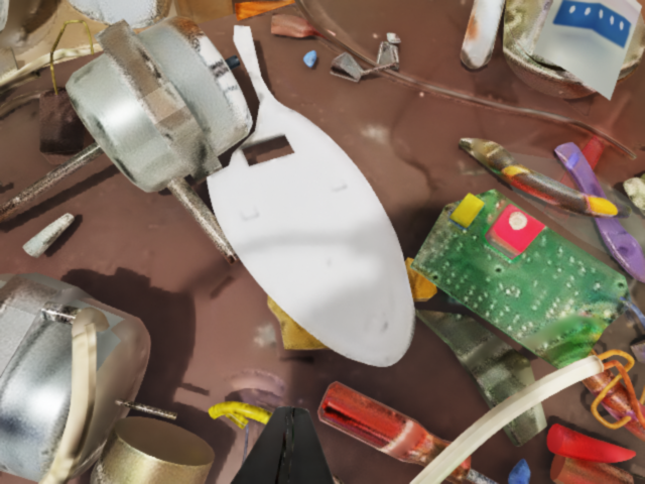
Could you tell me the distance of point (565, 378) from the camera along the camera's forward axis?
8.05 inches

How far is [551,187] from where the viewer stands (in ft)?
0.957

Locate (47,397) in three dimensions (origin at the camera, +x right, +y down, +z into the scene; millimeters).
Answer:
(-106, 60, 170)

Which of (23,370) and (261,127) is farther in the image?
(261,127)

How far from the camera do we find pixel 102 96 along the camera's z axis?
229 millimetres

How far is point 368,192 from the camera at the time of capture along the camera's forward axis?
10.80 inches

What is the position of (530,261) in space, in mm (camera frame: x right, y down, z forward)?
(127, 12, 269)

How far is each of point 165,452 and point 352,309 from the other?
0.113 metres

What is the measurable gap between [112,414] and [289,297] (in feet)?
0.335

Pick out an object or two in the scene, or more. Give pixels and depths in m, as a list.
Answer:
- green circuit board (492, 230): 0.264 m
- long white cable (462, 453): 0.191 m
- red handled screwdriver (339, 412): 0.231 m
- dark green shard (483, 348): 0.267 m
- silver motor (147, 119): 0.233 m
- white oval cover plate (288, 236): 0.259 m

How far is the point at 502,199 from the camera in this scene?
11.22 inches

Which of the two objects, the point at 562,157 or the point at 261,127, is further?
the point at 562,157

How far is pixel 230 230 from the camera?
259 mm

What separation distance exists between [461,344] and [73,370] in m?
0.205

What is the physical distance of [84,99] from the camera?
9.01 inches

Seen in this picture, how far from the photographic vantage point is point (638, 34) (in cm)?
34.9

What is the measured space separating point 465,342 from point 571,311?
64mm
